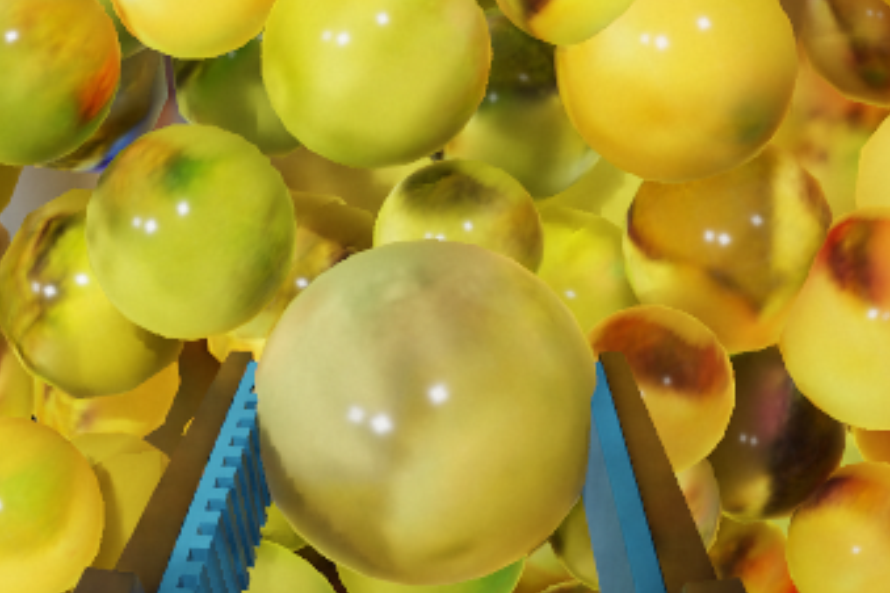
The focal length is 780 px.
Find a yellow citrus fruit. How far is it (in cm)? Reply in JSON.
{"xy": [434, 436], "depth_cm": 8.9}
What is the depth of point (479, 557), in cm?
9.6
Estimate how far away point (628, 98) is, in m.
0.152
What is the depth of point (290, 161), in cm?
23.6
